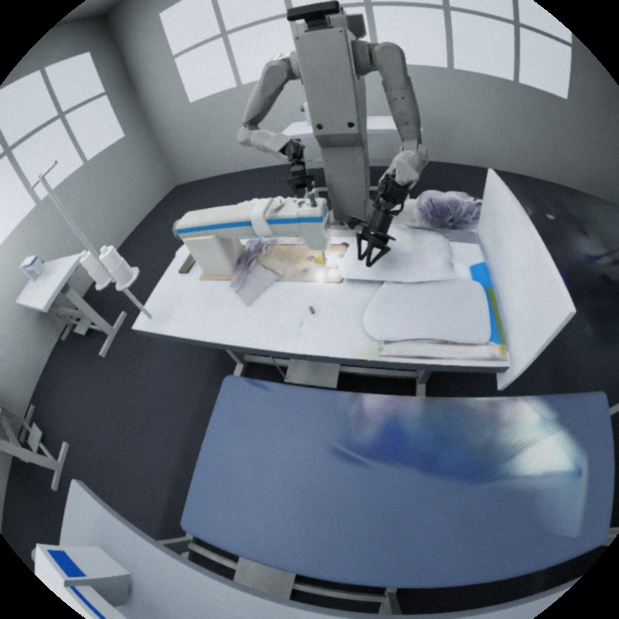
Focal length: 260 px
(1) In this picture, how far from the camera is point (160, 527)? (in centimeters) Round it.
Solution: 94 cm.
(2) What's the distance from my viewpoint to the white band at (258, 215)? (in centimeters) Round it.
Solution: 66 cm.
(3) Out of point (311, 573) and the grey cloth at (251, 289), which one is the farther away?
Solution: The grey cloth at (251, 289).
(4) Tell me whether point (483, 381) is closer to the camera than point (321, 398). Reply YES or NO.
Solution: NO.
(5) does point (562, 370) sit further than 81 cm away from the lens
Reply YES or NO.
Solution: YES.
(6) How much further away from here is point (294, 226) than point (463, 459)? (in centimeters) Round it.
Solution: 22 cm.
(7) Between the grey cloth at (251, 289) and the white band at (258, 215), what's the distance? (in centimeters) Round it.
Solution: 24 cm.
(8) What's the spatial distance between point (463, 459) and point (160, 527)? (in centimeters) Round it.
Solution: 154 cm.
